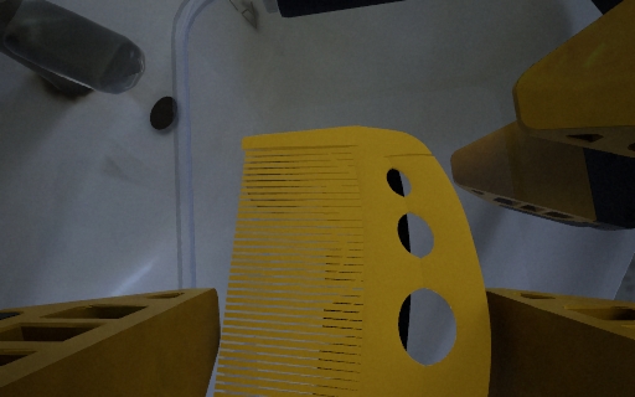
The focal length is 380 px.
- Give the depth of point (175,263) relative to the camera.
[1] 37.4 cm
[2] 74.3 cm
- 1
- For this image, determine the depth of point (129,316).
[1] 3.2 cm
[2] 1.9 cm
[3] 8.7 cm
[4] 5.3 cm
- 4
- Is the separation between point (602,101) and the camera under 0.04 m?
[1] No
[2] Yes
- 1
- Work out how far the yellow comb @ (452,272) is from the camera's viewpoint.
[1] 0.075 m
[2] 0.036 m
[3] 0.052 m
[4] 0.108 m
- 1
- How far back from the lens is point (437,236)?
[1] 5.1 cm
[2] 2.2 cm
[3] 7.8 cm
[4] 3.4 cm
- 3
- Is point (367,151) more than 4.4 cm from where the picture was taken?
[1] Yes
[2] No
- 1
